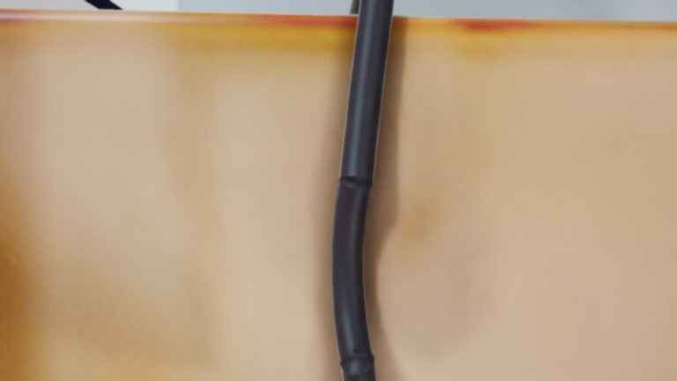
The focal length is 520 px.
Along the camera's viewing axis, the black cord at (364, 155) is 0.09 m out.
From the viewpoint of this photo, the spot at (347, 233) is 0.09 m away.
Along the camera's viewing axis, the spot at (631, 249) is 0.10 m out.
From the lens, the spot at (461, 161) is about 0.10 m away.
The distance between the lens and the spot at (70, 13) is 0.10 m.
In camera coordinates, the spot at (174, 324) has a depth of 0.10 m.
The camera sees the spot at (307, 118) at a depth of 0.10 m.
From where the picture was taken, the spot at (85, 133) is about 0.10 m away.
